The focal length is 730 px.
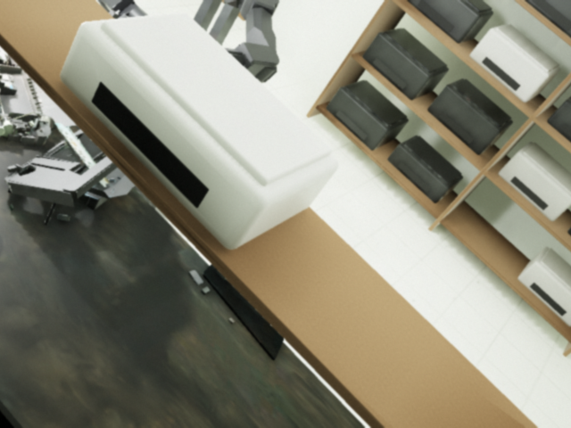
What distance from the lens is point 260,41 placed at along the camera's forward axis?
2556mm

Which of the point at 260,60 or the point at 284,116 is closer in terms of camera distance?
the point at 284,116

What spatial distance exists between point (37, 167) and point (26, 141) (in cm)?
18.7

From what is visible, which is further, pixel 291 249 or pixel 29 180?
pixel 29 180

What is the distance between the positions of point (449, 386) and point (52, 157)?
55.03 inches

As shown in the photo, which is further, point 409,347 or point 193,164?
point 409,347

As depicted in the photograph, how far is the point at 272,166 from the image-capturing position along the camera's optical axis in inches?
44.17

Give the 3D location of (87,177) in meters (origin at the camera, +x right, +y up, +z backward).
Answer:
(-0.539, 0.098, -1.976)

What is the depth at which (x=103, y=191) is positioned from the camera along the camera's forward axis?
2100 millimetres

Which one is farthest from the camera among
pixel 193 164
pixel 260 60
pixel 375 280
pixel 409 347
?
pixel 260 60

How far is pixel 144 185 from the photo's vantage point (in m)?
1.165

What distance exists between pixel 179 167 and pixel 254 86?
0.231 metres

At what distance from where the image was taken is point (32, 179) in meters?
1.991

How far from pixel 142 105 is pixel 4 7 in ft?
1.242

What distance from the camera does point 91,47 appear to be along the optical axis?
116.2 cm

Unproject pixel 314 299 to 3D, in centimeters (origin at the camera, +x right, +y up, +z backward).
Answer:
(4.7, -13.8, -117.5)

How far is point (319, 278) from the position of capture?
1220mm

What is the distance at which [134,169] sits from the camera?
117.0 cm

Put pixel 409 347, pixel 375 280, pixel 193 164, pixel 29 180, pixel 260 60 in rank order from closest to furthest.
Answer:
pixel 193 164, pixel 409 347, pixel 375 280, pixel 29 180, pixel 260 60

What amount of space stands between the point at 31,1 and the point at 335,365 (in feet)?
2.875

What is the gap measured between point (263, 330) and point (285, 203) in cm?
105.2

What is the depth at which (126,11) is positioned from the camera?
267.6 cm

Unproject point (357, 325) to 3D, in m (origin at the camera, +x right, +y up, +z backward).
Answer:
(0.117, -0.181, -1.185)
